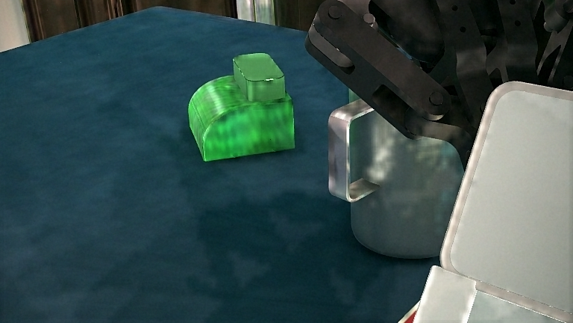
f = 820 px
1. Could you estimate how far the green toy block near [228, 105] is from the camera? I need it in cm. Round it.
53cm
2. Could you estimate how far pixel [529, 160] is from the camera? I need it in cm. Round it.
24cm
3. Could you estimate how far pixel [533, 226] is from the camera? I need it in cm. Round it.
24cm
4. Could you estimate how far pixel [521, 204] is from the camera? I need it in cm. Round it.
24cm
